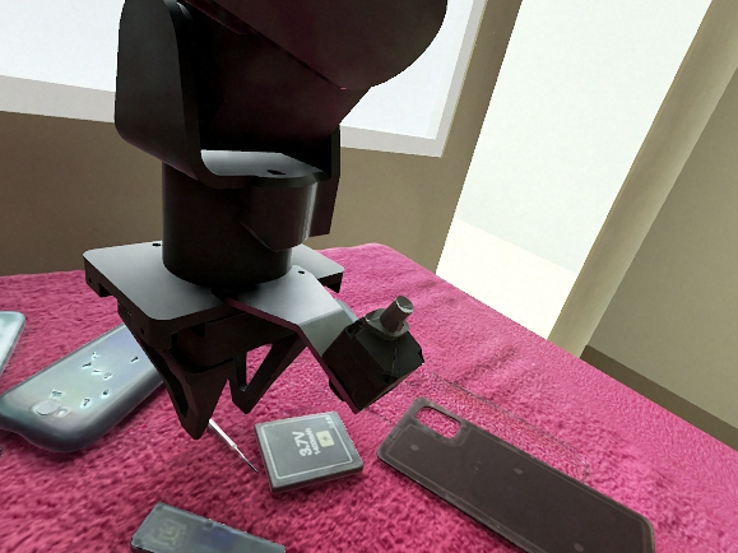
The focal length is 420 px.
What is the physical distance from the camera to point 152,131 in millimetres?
147

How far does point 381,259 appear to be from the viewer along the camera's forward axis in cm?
55.8

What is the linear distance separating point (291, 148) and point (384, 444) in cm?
18.3

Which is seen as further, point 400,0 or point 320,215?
point 320,215

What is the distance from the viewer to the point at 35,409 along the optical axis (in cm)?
21.8

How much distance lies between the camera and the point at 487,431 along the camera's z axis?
0.290 metres

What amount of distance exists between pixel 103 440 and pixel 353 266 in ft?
1.089

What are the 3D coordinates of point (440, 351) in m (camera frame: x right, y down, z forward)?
(0.065, 0.069, 0.378)

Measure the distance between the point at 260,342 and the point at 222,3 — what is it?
134mm

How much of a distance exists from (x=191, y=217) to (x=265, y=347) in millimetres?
183

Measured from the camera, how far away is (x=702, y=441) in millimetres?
340

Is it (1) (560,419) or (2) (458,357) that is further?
(2) (458,357)

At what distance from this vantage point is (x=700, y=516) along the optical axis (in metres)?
0.258

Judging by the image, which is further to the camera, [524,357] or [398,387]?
[524,357]

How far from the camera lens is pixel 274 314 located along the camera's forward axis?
0.526 feet

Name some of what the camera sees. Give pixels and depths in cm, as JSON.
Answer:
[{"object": "dark grey phone battery", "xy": [328, 450], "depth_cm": 24.0}, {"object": "dark phone back cover", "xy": [487, 464], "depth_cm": 26.2}]

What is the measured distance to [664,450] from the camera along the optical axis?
318 mm

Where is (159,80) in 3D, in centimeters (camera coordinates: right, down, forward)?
(-6.7, -6.2, 13.8)
